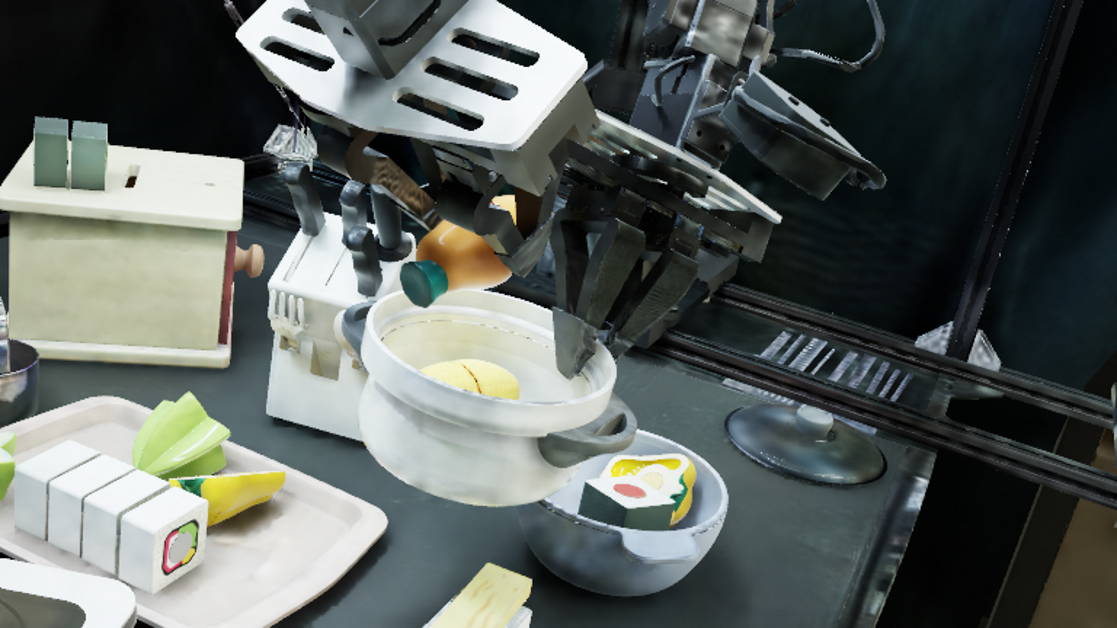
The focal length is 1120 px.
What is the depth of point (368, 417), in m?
0.506
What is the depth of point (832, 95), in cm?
104.4
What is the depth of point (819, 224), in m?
1.102
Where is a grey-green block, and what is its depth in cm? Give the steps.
Location: (86, 153)
Edges: (87, 190), (90, 122)
Apparent span = √((90 − 87)² + (190 − 122)²) = 68 px
Real span ≈ 4.7 cm
Distance from the camera = focal length × real span / apparent span = 1120 × 4.7 / 68 = 77.4 cm
